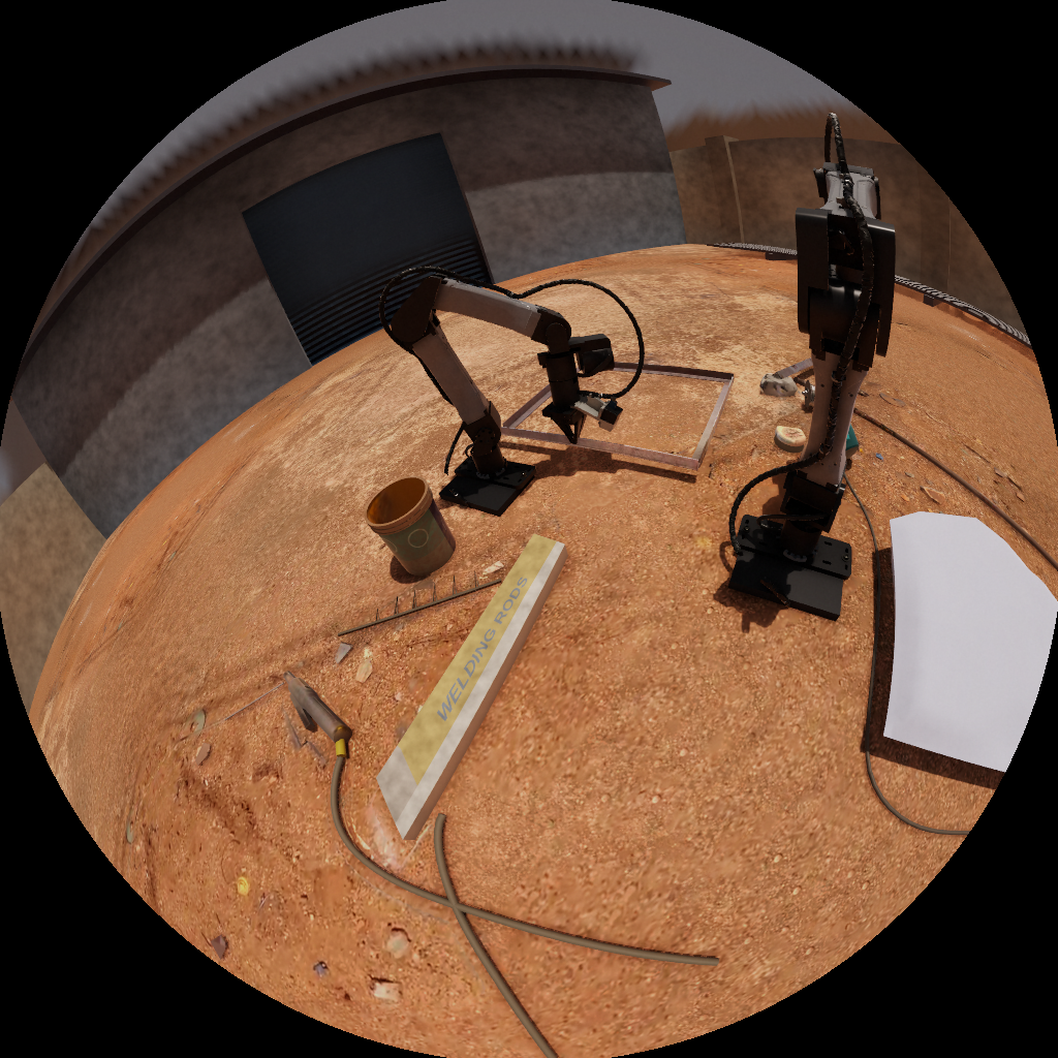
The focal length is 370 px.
(1) Length of the open cylindrical container?
Solution: About 0.188 m.
(2) Tell me if the open cylindrical container is wider than 0.21 m. (yes/no)
Solution: No.
(3) Looking at this photo, what's the depth of the large flat white slab?
Solution: About 0.300 m.
(4) Along the viewing direction, how far away is the open cylindrical container?
Solution: About 0.592 m.
